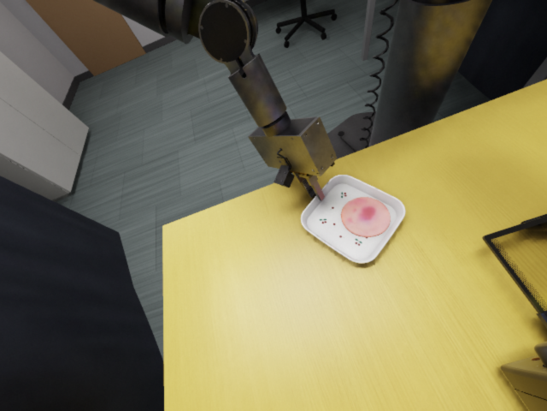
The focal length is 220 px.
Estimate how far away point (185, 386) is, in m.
0.351
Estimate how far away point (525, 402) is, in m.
0.241
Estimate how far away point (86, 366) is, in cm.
75.3
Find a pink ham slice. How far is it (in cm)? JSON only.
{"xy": [365, 223], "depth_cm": 40.3}
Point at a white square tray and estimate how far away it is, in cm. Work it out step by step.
Location: (325, 227)
Edge pixels: (331, 248), (372, 186)
Span in pixels = √((372 - 331)² + (248 - 186)²) = 74 px
Actual span ≈ 14.6 cm
Depth = focal length · actual span / span in pixels = 220 · 14.6 / 74 = 43.4 cm
